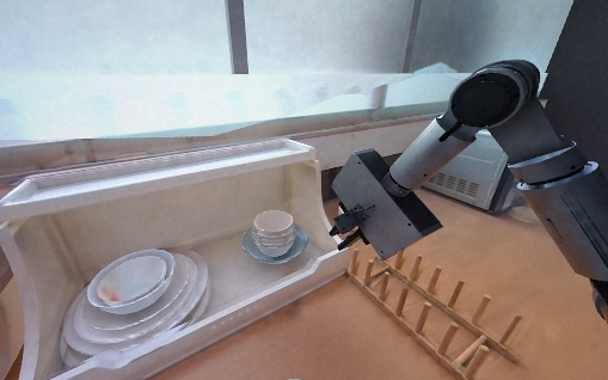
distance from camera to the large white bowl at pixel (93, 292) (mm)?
Roughly 367 mm from the viewpoint.
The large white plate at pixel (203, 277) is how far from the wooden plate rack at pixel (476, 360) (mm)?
roughly 471 mm
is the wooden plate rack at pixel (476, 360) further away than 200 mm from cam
yep
